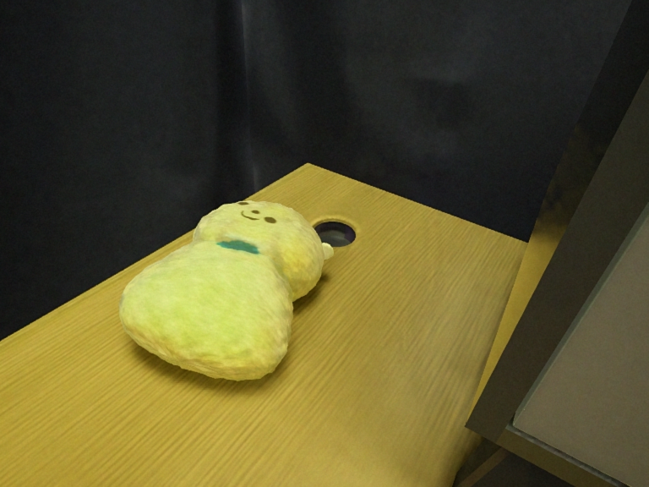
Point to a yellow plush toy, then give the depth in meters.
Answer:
(247, 313), 0.314 meters

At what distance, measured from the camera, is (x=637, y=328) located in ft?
0.463

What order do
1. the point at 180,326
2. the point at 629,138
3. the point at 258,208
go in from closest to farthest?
1. the point at 629,138
2. the point at 180,326
3. the point at 258,208

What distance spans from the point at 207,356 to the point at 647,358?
26.5 cm

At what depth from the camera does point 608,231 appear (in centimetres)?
12.9

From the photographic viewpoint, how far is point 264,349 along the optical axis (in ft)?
1.029

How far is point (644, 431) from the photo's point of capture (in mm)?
160

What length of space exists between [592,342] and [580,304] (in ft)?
0.061

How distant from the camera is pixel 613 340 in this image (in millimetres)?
148

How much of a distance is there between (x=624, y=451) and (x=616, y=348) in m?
0.055

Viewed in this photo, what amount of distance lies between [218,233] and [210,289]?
2.75 inches

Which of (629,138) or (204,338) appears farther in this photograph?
(204,338)

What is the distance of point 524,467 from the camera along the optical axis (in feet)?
0.797

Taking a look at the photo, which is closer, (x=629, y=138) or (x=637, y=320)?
(x=629, y=138)

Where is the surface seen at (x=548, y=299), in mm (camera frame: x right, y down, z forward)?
(83, 21, 152)

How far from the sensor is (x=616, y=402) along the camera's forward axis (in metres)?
0.160

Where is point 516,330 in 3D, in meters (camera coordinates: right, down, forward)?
(0.078, 0.035, 0.166)

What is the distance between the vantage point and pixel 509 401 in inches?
7.34
